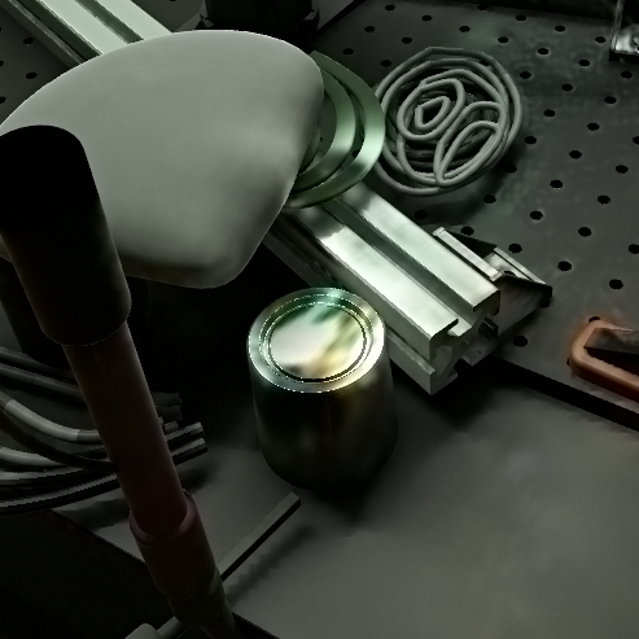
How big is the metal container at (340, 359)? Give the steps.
Real size: about 8.3 cm
Edge pixels: (308, 287), (337, 491)
Size in pixels = sqrt((337 - 308)^2 + (491 - 287)^2) = 206 px
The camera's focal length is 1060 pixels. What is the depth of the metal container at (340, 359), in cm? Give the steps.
Depth = focal length * real size / size in pixels = 1060 * 8.3 / 206 = 42.7 cm
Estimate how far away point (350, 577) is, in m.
0.405
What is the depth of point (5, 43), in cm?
63.5
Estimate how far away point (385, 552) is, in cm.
41.2
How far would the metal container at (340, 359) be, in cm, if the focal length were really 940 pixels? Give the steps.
Depth = focal length * real size / size in pixels = 940 * 8.3 / 206 = 37.9 cm
